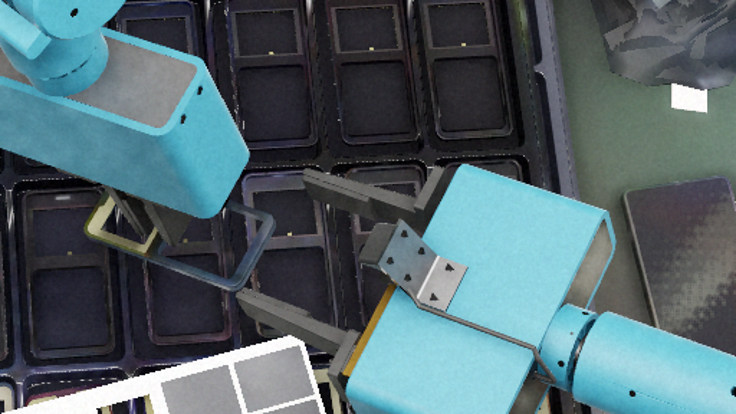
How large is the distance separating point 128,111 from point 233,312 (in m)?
0.26

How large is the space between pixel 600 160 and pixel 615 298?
0.09 metres

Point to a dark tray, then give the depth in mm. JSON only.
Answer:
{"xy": [528, 118], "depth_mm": 1300}

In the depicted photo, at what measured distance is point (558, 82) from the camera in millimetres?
1337

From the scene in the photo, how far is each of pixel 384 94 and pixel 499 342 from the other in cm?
30.4

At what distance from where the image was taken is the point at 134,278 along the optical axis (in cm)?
124.3

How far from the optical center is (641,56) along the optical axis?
53.60 inches

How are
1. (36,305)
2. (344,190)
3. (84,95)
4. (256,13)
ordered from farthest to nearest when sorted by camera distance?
(256,13) → (36,305) → (344,190) → (84,95)

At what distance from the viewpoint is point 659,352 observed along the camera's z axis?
1.02 meters

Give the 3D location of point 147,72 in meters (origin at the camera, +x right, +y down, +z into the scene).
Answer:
(-0.107, -0.065, 1.012)

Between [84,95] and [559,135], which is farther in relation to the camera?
[559,135]

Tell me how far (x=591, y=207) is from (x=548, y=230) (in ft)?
0.08

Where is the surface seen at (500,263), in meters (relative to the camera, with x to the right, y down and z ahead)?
(0.068, 0.029, 1.060)

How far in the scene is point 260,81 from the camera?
129.7 centimetres

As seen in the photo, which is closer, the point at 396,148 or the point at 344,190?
the point at 344,190

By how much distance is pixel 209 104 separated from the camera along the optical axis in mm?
1017

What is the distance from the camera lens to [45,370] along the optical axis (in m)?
1.21

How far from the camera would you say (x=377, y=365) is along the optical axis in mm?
1048
